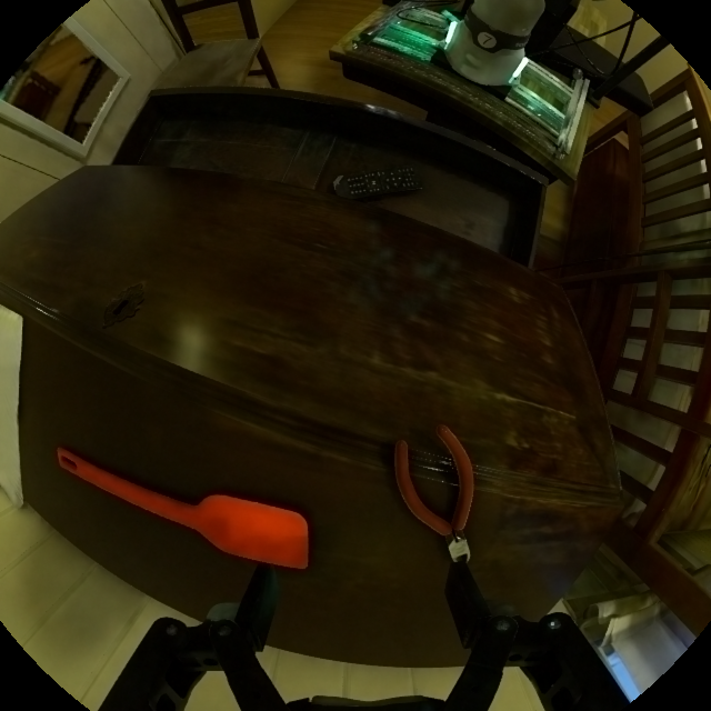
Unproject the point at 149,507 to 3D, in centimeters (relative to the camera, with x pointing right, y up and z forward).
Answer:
(-16.6, -12.2, 18.5)

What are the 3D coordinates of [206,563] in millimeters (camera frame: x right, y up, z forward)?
(-131, -182, 202)

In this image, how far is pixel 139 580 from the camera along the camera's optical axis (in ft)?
0.687

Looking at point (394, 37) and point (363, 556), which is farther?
point (394, 37)

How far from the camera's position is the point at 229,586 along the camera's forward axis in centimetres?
20.4

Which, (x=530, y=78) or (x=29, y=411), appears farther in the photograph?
(x=530, y=78)

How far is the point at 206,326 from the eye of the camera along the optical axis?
212 mm

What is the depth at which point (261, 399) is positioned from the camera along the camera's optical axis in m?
0.189

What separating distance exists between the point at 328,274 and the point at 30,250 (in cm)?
40.2

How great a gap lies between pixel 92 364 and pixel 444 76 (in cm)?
72.1

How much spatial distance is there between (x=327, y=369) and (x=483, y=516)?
0.161 m

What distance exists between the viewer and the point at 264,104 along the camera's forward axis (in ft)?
1.474

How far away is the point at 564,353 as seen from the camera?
0.296 meters

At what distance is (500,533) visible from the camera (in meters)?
0.196

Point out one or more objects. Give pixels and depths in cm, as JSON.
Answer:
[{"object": "remote control", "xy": [347, 188], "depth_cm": 49.6}, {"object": "spatula scraper", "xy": [274, 532], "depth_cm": 18.5}, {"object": "pliers", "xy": [459, 544], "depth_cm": 18.5}, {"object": "desk lid", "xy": [361, 327], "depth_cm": 24.6}]

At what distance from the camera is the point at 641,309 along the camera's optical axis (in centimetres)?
64.7

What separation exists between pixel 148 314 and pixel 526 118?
0.703 metres

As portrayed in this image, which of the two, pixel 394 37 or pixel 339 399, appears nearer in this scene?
pixel 339 399
